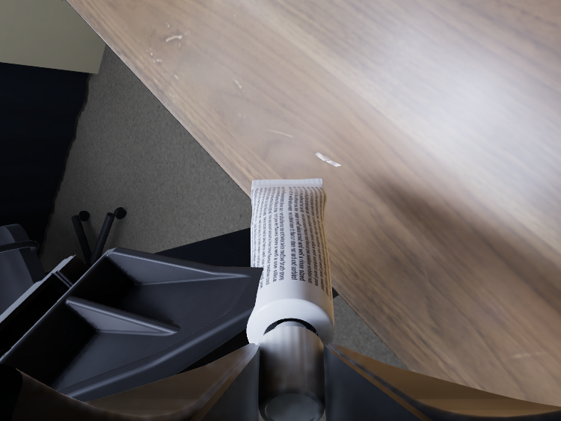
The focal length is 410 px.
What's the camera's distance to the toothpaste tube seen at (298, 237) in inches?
5.2

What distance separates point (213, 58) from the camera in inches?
12.2

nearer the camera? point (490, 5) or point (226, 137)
point (490, 5)

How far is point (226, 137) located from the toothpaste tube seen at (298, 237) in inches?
7.8

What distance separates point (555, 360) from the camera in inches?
7.9

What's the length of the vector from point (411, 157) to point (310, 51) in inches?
3.7

